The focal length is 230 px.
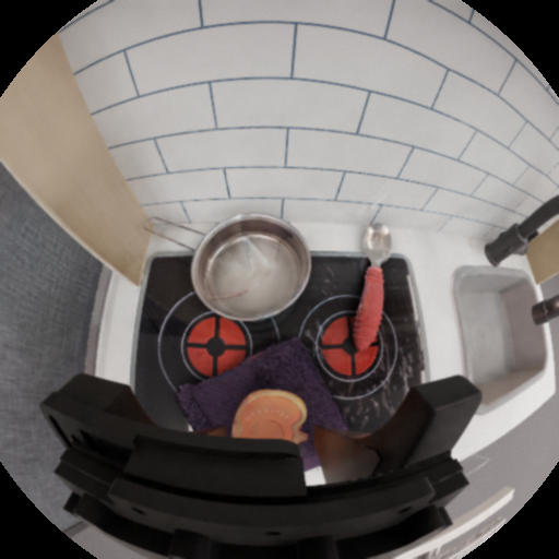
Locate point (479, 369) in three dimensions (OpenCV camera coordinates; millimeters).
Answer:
(301, 135, 233)

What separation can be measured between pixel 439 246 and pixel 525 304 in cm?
23.8

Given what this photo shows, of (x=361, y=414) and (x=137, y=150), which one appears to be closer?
(x=137, y=150)

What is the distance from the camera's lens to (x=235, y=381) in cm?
16.0

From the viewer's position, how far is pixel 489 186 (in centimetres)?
15.4

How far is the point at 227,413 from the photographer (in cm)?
14.9

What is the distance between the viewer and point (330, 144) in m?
0.146

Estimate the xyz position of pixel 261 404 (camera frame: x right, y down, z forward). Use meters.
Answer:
(-0.011, 0.079, 0.130)

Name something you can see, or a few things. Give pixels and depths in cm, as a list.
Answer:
- spoon (371, 245): 22.2 cm
- silver pot (241, 280): 20.3 cm

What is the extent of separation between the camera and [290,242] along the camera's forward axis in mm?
208

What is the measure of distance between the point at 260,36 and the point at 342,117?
0.076 metres

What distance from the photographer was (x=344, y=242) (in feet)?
0.749

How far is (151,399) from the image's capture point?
0.518 ft

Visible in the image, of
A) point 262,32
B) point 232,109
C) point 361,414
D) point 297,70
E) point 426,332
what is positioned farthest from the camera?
point 426,332

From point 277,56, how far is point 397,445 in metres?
0.178

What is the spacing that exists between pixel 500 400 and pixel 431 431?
274mm

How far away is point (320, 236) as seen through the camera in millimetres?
230

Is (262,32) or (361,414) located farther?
(361,414)
